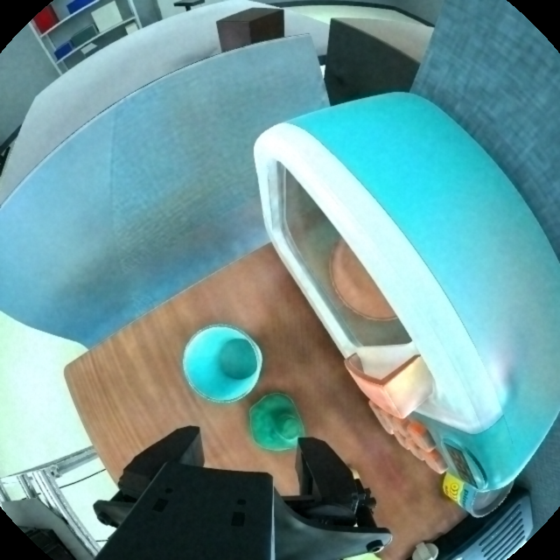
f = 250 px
Q1. Which is the far one, the teal toy microwave at x=422, y=283 or the spot at pixel x=159, y=416?
A1. spot at pixel x=159, y=416

Q2. Tell me the distance between the camera and the spot at pixel x=255, y=406. (in cm)
A2. 17.9

Q3. How far does the camera sit from the cup at x=237, y=363, in cm?
A3. 20.7

